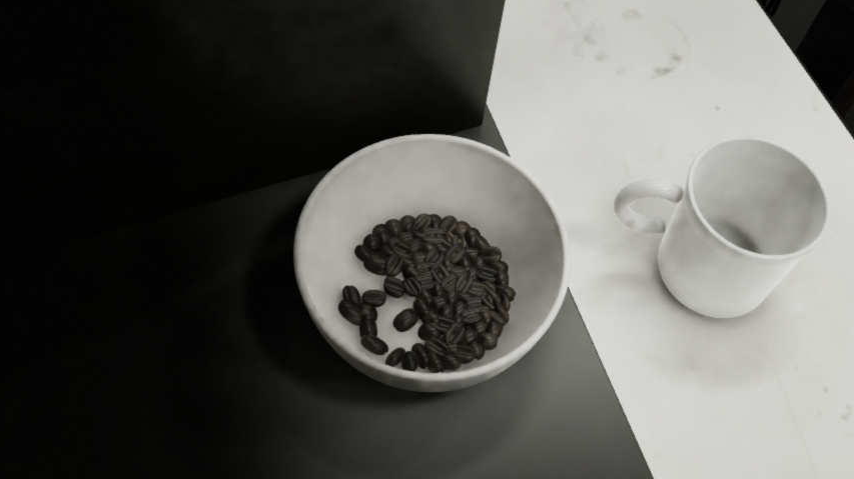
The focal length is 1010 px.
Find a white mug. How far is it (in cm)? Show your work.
Position in the image: (715, 245)
Edge pixels: (659, 269), (807, 162)
Apparent size = √((807 − 659)² + (269 − 162)²) = 183 px
Physical size ≈ 9.7 cm
Depth = focal length × physical size ÷ apparent size = 1010 × 9.7 ÷ 183 = 53.5 cm
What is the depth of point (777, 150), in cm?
52.3
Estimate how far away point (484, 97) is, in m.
0.496
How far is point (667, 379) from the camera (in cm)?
53.5
